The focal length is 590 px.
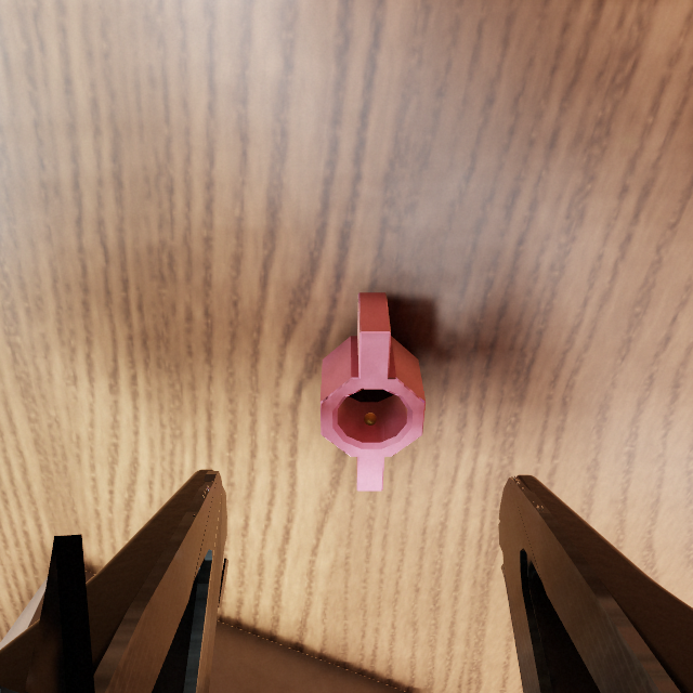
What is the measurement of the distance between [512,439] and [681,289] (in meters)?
0.052

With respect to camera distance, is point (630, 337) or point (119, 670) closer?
point (119, 670)

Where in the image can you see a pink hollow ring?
(377, 440)

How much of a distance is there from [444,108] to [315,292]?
0.146ft

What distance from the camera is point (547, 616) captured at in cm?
9.4

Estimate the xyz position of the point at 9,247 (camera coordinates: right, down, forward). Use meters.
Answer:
(-0.069, -0.020, 0.121)

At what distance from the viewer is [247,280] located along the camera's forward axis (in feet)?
0.411

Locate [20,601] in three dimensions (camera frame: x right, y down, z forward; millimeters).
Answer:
(-105, 82, 189)

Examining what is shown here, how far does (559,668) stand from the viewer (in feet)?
0.294

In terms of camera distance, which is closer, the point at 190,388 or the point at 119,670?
the point at 119,670

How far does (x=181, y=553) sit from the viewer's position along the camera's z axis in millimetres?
80

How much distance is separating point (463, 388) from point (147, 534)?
0.271 feet

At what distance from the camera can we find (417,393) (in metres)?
0.122

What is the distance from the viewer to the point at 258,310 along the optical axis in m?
0.129

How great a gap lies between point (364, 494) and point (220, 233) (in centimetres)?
8.2

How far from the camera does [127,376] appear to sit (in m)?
0.139

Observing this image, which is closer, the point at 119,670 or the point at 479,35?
the point at 119,670

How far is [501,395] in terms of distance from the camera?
0.143 metres
